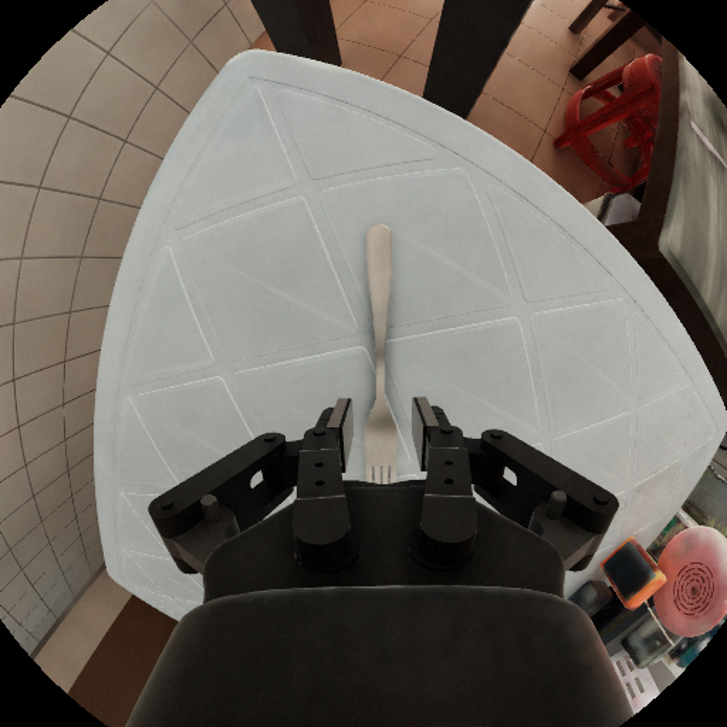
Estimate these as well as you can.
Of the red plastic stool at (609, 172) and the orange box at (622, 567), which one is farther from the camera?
the red plastic stool
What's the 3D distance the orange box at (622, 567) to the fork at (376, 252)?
492 mm
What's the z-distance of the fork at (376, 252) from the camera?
191 mm
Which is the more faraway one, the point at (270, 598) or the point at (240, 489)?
the point at (240, 489)
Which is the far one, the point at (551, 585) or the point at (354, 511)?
the point at (354, 511)
